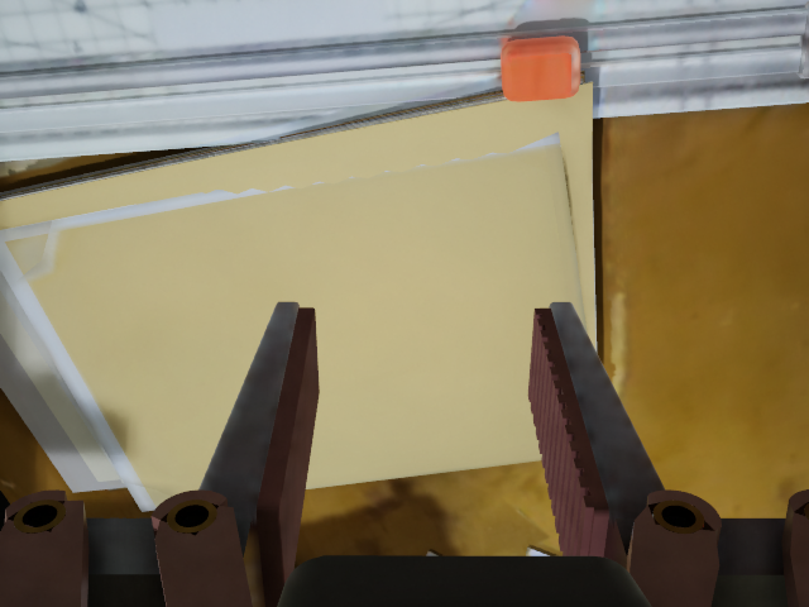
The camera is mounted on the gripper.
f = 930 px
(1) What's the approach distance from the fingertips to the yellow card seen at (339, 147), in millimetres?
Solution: 150 mm ahead.
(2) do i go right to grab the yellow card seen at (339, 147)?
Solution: nope
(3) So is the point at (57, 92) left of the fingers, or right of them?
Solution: Left.
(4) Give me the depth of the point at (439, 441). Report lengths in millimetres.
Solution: 396 mm from the camera.
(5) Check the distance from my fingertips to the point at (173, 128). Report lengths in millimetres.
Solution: 179 mm.
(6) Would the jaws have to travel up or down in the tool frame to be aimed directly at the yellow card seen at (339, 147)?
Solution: To aim directly at the yellow card seen at (339, 147), the end effector must shift, in its own frame, down.
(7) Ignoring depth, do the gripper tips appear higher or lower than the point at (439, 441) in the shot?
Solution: The gripper tips are higher in the shot.
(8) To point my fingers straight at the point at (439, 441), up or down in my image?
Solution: Shift down, then it points at the point at (439, 441).
